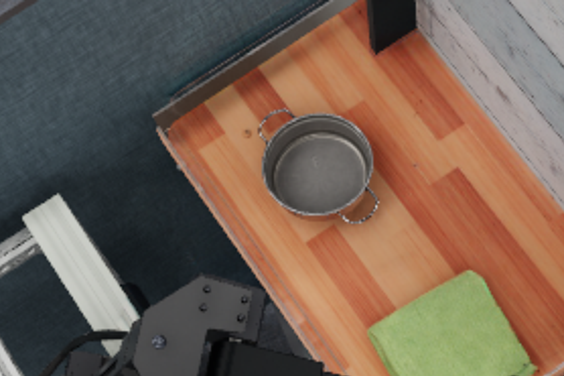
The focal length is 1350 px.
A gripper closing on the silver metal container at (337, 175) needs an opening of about 0.10 m.
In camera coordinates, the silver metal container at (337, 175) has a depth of 1.22 m.
